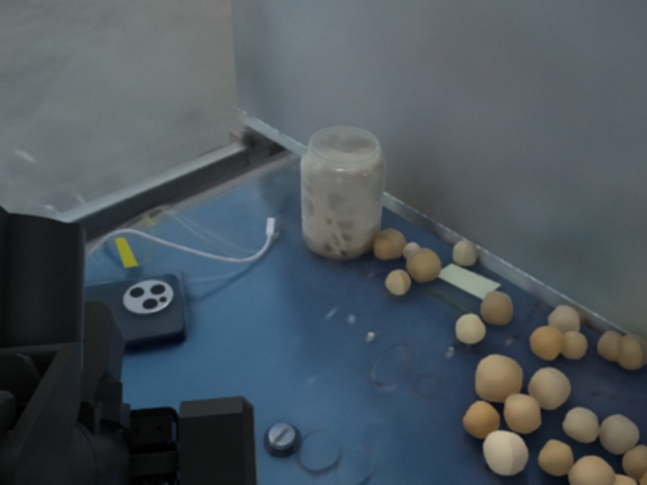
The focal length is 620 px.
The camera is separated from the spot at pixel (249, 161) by 0.89 meters.
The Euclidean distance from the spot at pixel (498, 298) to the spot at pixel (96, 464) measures 0.40 meters.
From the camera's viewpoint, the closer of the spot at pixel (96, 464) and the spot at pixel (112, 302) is the spot at pixel (96, 464).
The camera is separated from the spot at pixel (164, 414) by 0.36 meters.
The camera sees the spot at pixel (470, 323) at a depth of 0.56 meters.
